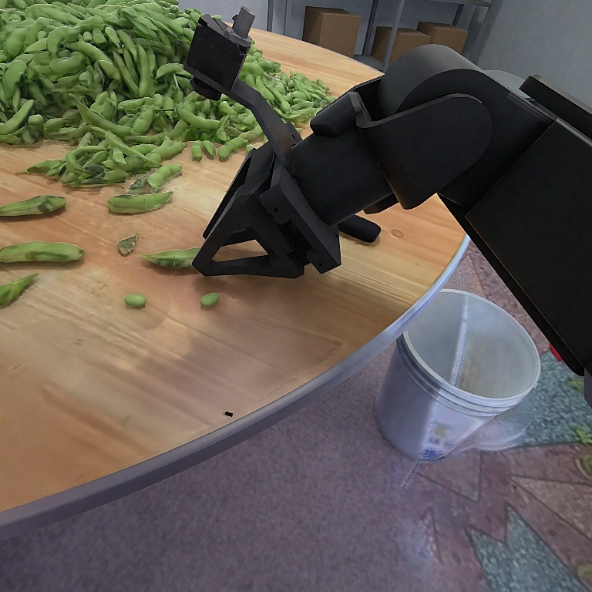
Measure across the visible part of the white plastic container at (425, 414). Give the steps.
Real size ≈ 44.8 cm
Edge pixels: (392, 445), (510, 315)
Size in the image = √((510 - 392)² + (445 - 315)²) = 176 px
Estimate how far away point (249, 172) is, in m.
0.23
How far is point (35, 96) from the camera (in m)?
0.40
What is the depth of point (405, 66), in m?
0.20
